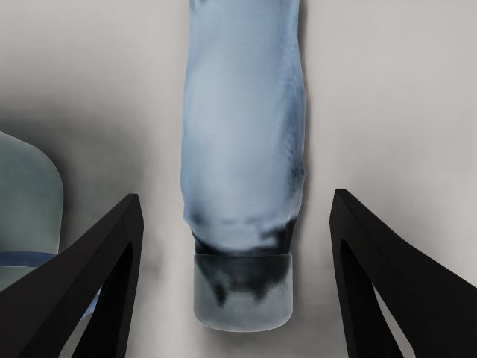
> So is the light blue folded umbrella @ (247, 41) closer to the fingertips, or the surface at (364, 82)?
the light blue folded umbrella @ (247, 41)
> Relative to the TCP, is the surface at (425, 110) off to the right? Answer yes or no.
yes
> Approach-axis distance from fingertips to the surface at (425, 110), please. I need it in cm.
10 cm
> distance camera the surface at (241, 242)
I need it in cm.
18 cm
